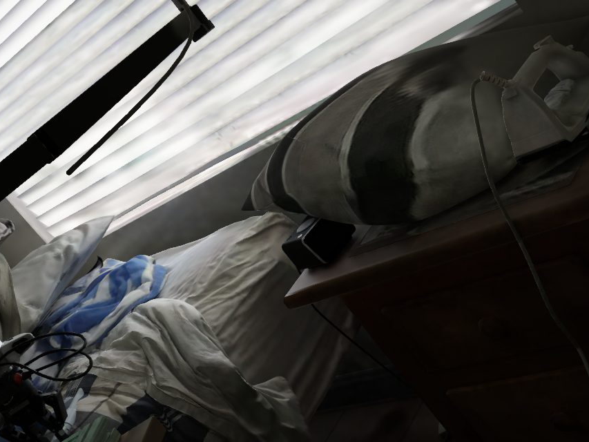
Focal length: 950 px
[INFO] the white flat pillow at x=70, y=255 depth: 7.5 feet
[INFO] distance camera to the white iron at x=575, y=117: 4.4 feet
[INFO] extra depth of pixel x=344, y=405 over the white sheet at x=167, y=327: 2.7 feet
